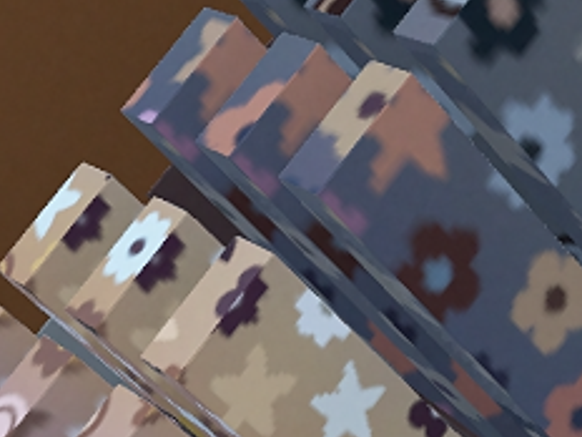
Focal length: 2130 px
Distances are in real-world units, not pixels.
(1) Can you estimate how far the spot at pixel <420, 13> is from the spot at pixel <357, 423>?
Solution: Around 7.8 cm
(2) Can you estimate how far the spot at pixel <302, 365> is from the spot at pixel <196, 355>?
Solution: Around 2.4 cm
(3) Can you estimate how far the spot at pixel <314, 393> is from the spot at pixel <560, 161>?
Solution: Around 6.7 cm
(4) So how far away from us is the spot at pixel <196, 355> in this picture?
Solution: Around 38.2 cm
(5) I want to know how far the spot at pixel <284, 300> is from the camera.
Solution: Around 39.0 cm
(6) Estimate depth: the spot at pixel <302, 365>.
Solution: Around 39.6 cm
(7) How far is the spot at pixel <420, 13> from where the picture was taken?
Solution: Around 40.1 cm
